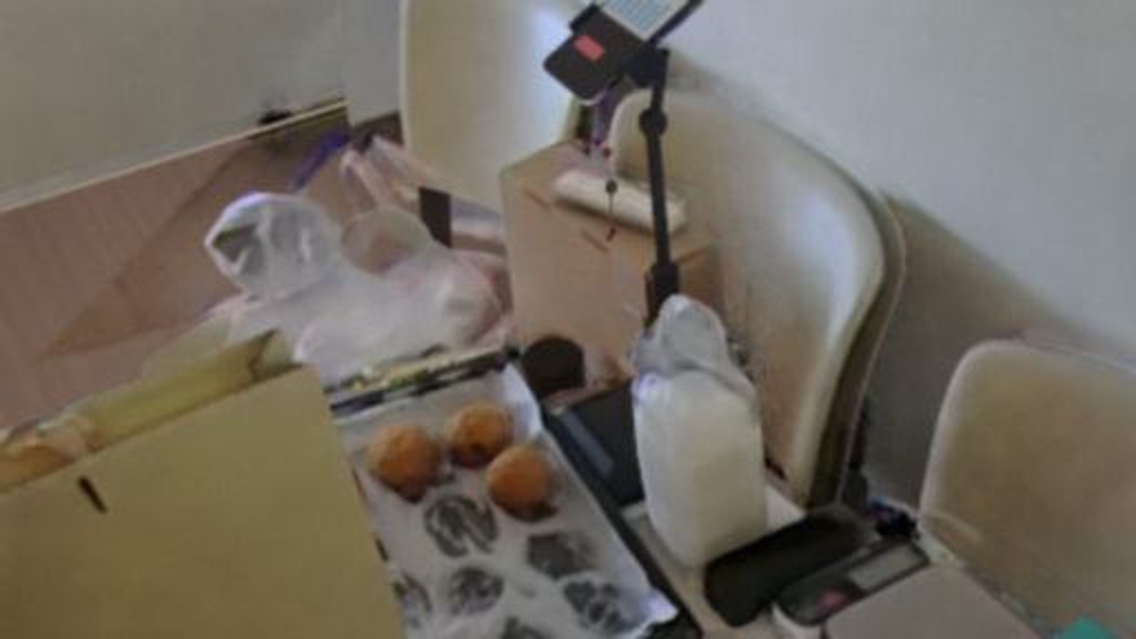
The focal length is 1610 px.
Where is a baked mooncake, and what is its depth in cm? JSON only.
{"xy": [526, 498], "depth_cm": 123.9}
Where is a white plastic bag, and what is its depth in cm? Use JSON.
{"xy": [677, 449], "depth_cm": 112.9}
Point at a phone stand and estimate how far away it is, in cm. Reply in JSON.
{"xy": [631, 43], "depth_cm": 109.5}
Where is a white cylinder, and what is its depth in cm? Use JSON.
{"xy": [566, 185], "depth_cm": 155.0}
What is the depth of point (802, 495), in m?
1.456
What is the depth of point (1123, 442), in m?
1.203
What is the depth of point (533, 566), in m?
1.214
